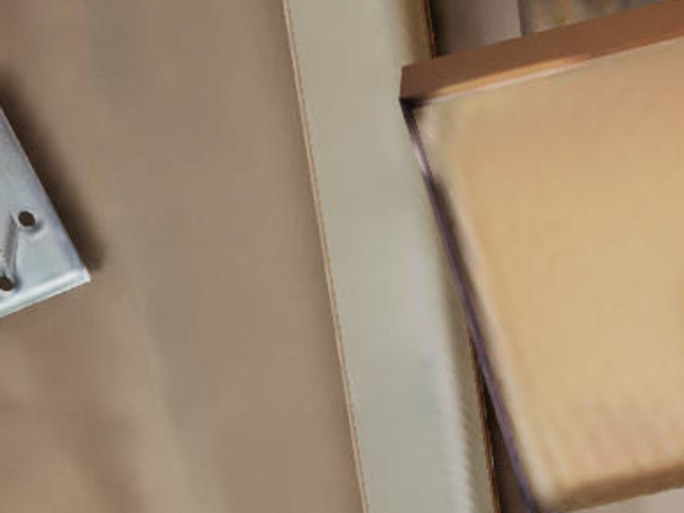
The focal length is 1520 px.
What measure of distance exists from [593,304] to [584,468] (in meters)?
0.018

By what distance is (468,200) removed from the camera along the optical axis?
0.475ft

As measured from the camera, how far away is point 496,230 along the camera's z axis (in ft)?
0.478

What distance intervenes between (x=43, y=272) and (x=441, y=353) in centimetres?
7.3

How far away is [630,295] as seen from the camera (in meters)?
0.147

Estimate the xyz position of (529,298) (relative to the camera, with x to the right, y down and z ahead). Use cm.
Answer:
(1.8, 0.4, 14.8)

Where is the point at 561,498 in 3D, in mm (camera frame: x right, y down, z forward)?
(22, 25, 155)

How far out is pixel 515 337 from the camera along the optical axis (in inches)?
5.88

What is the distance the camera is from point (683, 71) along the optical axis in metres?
0.139

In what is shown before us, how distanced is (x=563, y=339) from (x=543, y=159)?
1.9 cm

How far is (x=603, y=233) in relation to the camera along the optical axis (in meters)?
0.145

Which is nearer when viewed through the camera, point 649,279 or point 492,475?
point 649,279

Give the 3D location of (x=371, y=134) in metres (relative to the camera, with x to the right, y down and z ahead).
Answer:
(0.005, -0.021, 0.258)

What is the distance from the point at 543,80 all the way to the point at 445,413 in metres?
0.142

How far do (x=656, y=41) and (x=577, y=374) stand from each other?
3.4 cm

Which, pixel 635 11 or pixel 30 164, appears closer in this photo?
pixel 635 11

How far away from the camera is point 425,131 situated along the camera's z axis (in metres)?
0.143

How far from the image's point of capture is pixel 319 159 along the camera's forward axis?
0.260 meters

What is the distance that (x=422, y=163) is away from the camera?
0.144 meters

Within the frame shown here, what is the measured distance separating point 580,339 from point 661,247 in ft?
0.040
